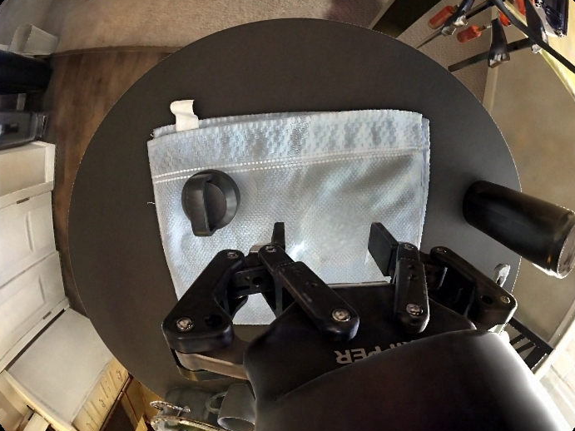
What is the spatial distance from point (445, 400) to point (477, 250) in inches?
19.28

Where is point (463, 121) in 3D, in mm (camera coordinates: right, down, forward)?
(285, -151, 305)

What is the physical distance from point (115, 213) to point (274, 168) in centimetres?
28.8

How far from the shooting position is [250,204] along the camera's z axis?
33.8 centimetres

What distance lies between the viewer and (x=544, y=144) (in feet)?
1.83

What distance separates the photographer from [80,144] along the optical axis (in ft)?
3.38

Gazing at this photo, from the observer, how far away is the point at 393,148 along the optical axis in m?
0.32

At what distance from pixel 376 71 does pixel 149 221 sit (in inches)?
16.37

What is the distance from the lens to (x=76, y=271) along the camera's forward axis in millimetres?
393

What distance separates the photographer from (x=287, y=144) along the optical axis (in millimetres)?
314

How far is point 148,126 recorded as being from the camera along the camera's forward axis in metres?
0.31

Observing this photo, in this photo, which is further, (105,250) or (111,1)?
(111,1)

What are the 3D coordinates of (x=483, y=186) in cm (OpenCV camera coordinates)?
(31.0, -4.5, 30.0)

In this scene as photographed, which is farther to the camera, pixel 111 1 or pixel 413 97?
pixel 111 1

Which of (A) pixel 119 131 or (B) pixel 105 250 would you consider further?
(B) pixel 105 250

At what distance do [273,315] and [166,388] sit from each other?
445 mm

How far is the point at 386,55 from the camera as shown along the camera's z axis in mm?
282

